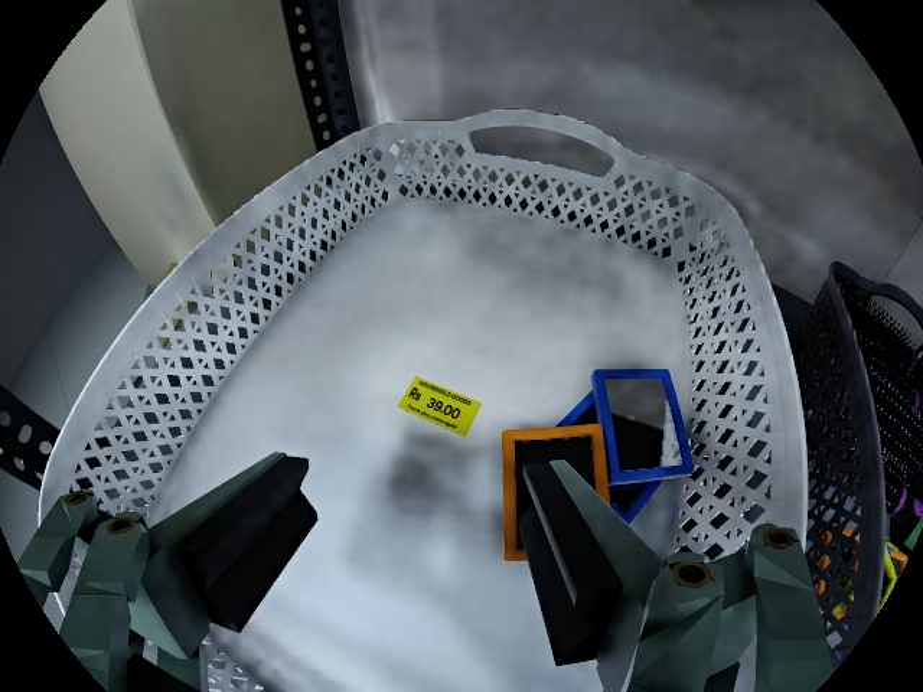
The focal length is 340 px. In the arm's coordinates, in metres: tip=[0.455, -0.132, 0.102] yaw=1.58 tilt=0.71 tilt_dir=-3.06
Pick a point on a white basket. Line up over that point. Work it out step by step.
White basket: pixel (397, 437)
Spot straight below the gripper: (433, 508)
Gap right in the image ~ -0.018 m
Gap up in the image ~ 0.031 m
Image right, in the arm's axes = (cos(yaw), sin(yaw)) = (cos(1.58), sin(1.58)) = (-0.009, 1.000)
Image up, in the arm's axes = (-sin(yaw), cos(yaw)) = (-1.000, -0.009)
Move = gap right * image right + gap up * image up = -0.018 * (-0.009, 1.000) + 0.031 * (-1.000, -0.009) = (-0.031, -0.018) m
New position = tip + move = (0.455, -0.132) + (-0.031, -0.018) = (0.424, -0.150) m
Distance to move = sqrt((-0.031)**2 + (-0.018)**2) = 0.036 m
Lined up before moving (within 0.02 m)? 0.036 >= 0.02, so no
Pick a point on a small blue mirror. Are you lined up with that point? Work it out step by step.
Small blue mirror: pixel (648, 434)
Spot straight below the gripper: (433, 508)
Gap right in the image ~ 0.092 m
Gap up in the image ~ 0.023 m
Image right, in the arm's axes = (cos(yaw), sin(yaw)) = (cos(1.58), sin(1.58)) = (-0.009, 1.000)
Image up, in the arm's axes = (-sin(yaw), cos(yaw)) = (-1.000, -0.009)
Move = gap right * image right + gap up * image up = 0.092 * (-0.009, 1.000) + 0.023 * (-1.000, -0.009) = (-0.024, 0.092) m
New position = tip + move = (0.455, -0.132) + (-0.024, 0.092) = (0.431, -0.040) m
Distance to move = sqrt((-0.024)**2 + 0.092**2) = 0.095 m
Lined up (within 0.02 m)? 0.095 >= 0.02, so no
